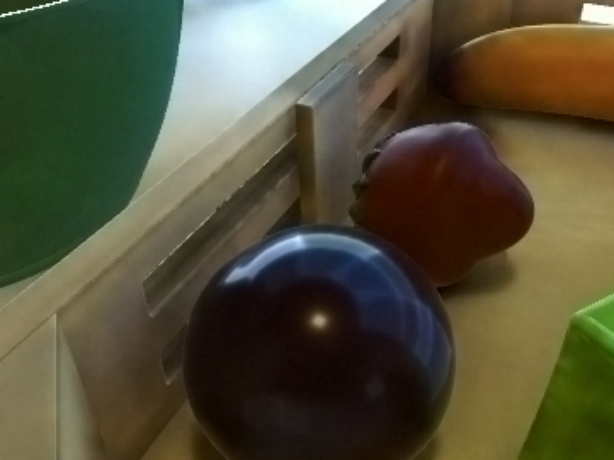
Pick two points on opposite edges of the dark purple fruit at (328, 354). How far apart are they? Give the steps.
Real size ≈ 5.0 cm
Edge pixels: (185, 390), (452, 323)
Size in the image = √((452 - 185)² + (390 - 323)²) = 275 px
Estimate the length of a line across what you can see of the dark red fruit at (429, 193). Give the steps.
Real size ≈ 4.3 cm
Edge pixels: (386, 136), (480, 260)
Size in the image = √((480 - 386)² + (260 - 136)²) = 156 px
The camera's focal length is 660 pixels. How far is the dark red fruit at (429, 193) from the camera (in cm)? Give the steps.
Distance from the camera = focal length × real size / size in the image = 660 × 4.3 / 156 = 18.2 cm
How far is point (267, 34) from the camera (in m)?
0.357
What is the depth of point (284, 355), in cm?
10.8
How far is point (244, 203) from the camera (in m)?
0.166
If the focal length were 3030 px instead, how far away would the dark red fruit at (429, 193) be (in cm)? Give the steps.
Distance from the camera = focal length × real size / size in the image = 3030 × 4.3 / 156 = 83.5 cm
